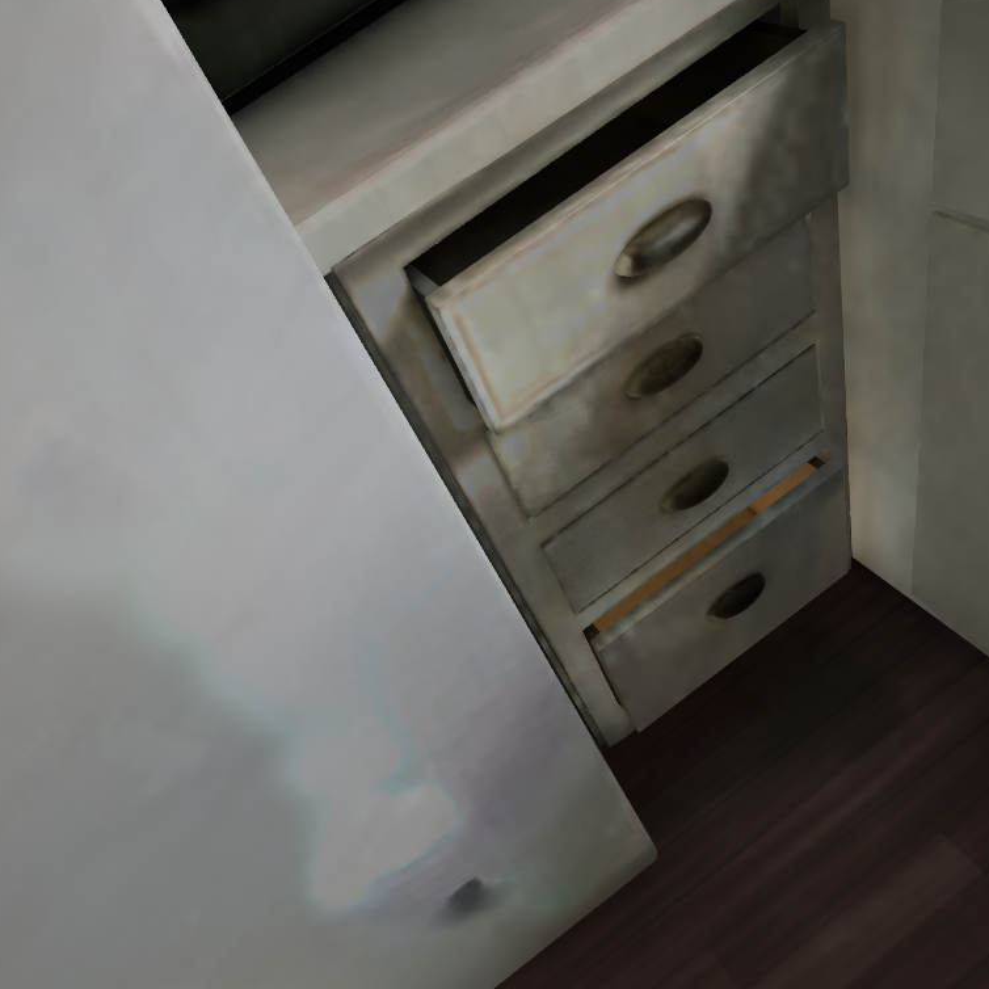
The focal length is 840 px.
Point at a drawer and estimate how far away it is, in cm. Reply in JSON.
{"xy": [767, 433], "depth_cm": 87.5}
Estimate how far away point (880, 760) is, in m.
1.040
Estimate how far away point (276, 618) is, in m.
0.467
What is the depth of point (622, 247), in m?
0.584
